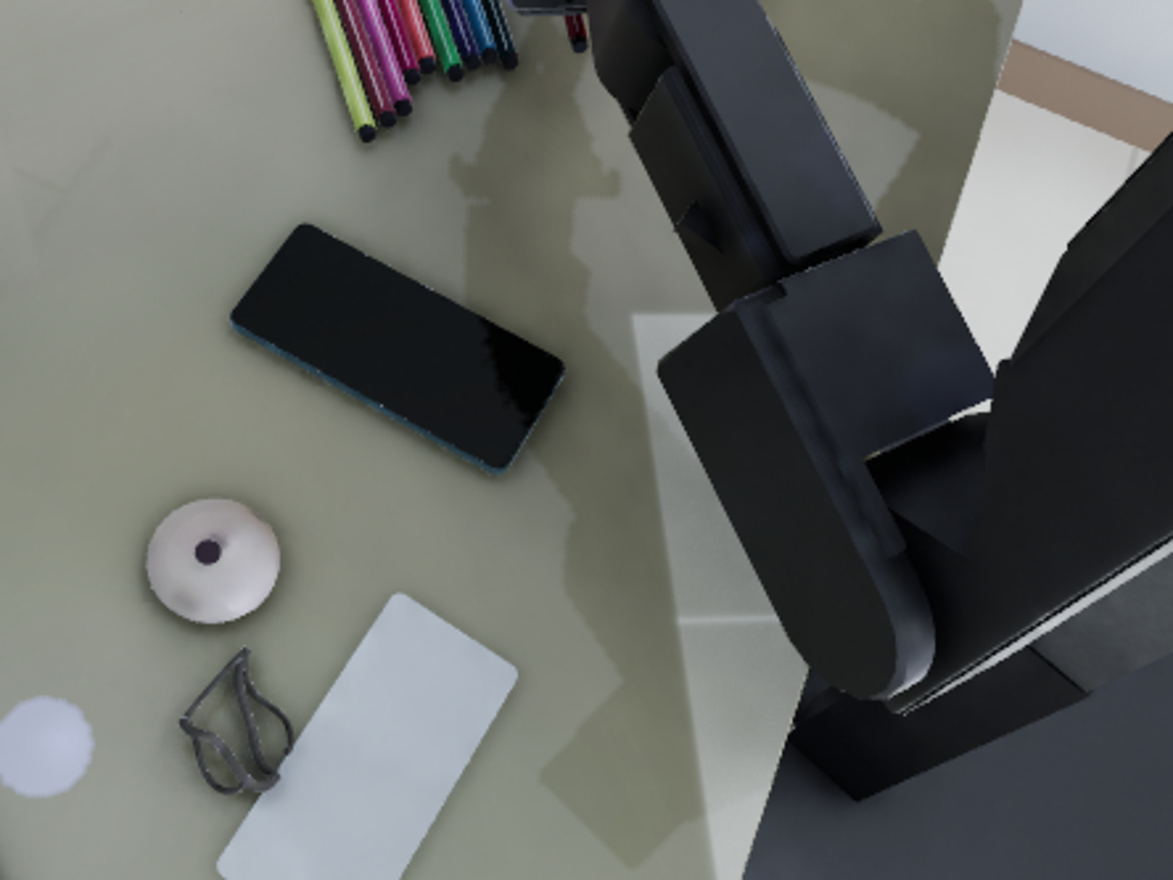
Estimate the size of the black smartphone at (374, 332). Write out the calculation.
True size ≈ 16.3 cm
Edges: (262, 269), (536, 422)
Apparent size = √((536 − 262)² + (422 − 269)²) = 314 px
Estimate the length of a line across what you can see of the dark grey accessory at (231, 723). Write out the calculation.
True size ≈ 5.3 cm
Edges: (208, 682), (269, 790)
Apparent size = √((269 − 208)² + (790 − 682)²) = 124 px
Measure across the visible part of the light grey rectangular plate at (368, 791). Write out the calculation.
True size ≈ 7.0 cm
Edges: (303, 732), (435, 819)
Apparent size = √((435 − 303)² + (819 − 732)²) = 158 px
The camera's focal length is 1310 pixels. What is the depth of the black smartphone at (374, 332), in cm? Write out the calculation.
Distance = focal length × true size ÷ apparent size = 1310 × 16.3 ÷ 314 = 68.0 cm
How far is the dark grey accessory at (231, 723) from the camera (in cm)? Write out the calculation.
Distance = focal length × true size ÷ apparent size = 1310 × 5.3 ÷ 124 = 56.0 cm
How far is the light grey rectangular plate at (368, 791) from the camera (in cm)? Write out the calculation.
Distance = focal length × true size ÷ apparent size = 1310 × 7.0 ÷ 158 = 58.0 cm
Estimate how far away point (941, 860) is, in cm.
109.9
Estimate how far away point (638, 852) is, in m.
0.58
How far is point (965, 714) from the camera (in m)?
0.91
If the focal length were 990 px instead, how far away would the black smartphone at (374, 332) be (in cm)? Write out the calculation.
Distance = focal length × true size ÷ apparent size = 990 × 16.3 ÷ 314 = 51.4 cm
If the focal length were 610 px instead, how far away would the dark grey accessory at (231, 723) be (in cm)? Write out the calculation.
Distance = focal length × true size ÷ apparent size = 610 × 5.3 ÷ 124 = 26.1 cm
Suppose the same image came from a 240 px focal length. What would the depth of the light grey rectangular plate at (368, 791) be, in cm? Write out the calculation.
Distance = focal length × true size ÷ apparent size = 240 × 7.0 ÷ 158 = 10.6 cm
